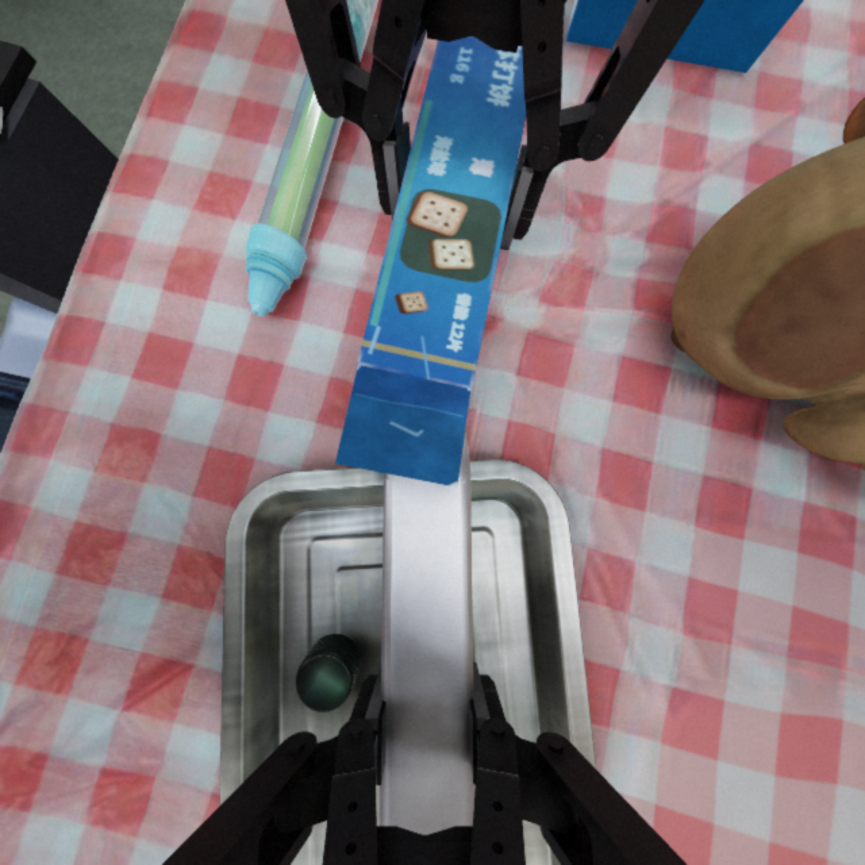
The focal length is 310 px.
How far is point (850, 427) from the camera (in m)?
0.138
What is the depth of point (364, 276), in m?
0.202
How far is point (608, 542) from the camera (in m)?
0.182
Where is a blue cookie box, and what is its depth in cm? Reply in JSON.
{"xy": [435, 326], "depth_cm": 13.7}
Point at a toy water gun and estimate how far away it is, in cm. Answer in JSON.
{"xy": [303, 168], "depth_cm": 18.2}
